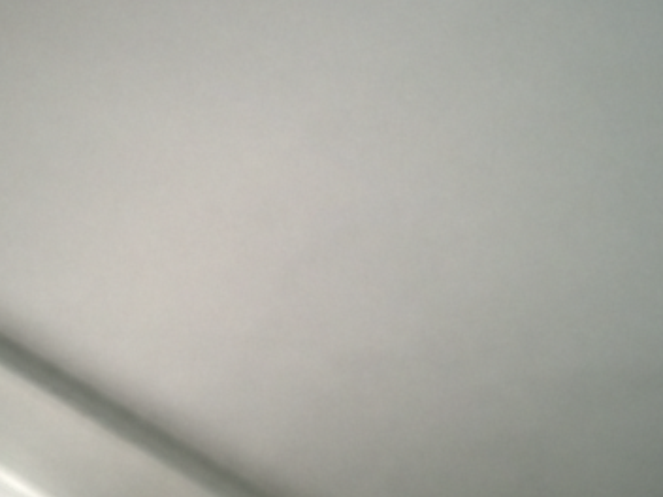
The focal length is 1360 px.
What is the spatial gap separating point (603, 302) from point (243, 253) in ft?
0.164

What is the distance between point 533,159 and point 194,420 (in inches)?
2.52

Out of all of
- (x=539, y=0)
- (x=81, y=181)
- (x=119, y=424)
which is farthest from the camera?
(x=539, y=0)

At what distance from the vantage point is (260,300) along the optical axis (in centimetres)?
18.5

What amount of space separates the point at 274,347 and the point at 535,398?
35 mm

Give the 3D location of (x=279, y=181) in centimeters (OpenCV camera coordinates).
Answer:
(-0.7, -1.0, 19.5)

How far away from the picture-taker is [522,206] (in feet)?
0.639

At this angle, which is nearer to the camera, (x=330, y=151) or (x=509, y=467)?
(x=509, y=467)

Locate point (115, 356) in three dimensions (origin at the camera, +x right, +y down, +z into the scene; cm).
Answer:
(-2.9, 1.4, 17.9)

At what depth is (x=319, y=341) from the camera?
182 mm

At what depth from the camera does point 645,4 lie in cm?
21.6

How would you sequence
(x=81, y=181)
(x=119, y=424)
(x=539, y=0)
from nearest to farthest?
(x=119, y=424)
(x=81, y=181)
(x=539, y=0)

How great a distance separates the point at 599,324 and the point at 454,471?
0.030m

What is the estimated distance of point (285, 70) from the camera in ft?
0.676

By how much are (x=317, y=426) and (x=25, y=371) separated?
3.8 cm

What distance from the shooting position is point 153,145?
0.198m

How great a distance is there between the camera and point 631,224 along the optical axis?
194mm

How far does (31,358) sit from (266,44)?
63mm

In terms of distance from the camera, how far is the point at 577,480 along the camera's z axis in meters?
0.173

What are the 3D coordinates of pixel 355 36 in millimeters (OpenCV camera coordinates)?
(4, -33, 210)

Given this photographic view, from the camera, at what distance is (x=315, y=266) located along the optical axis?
0.188m

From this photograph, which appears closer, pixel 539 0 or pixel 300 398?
pixel 300 398

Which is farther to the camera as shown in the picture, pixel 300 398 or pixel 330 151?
pixel 330 151
